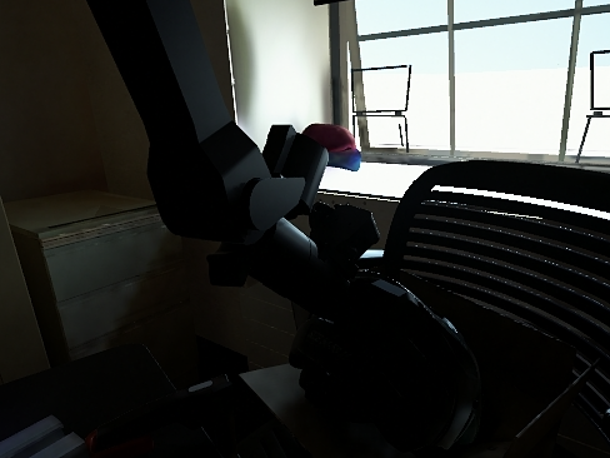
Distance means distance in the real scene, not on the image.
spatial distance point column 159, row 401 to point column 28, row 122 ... 164 centimetres
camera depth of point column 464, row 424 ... 47 centimetres
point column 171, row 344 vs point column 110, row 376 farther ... Point column 171, row 344
